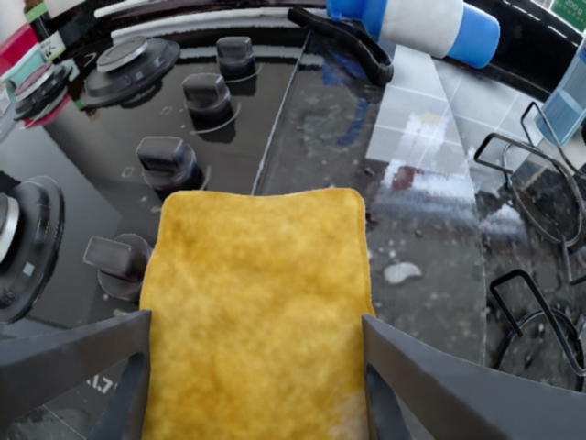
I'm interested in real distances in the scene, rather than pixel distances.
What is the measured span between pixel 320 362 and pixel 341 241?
0.037 meters

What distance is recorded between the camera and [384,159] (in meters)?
0.181

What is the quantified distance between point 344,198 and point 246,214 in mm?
33

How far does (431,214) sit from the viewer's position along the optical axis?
159 mm

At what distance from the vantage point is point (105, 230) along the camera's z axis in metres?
0.152

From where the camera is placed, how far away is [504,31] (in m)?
0.238

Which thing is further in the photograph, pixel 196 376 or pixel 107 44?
pixel 107 44

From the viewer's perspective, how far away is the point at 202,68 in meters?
0.239

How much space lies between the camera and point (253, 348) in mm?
66

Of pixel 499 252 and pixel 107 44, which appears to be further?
pixel 107 44

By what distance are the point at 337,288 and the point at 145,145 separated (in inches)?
5.46

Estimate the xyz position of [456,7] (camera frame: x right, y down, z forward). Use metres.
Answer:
(0.173, -0.224, 0.180)

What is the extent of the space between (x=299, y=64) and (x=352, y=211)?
221 millimetres

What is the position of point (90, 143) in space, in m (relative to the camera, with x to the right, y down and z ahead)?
(-0.193, -0.073, 0.195)

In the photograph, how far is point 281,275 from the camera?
0.258 ft

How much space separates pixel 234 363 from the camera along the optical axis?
0.214 ft

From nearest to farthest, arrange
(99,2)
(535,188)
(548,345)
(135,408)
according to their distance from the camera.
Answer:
(135,408) → (548,345) → (535,188) → (99,2)
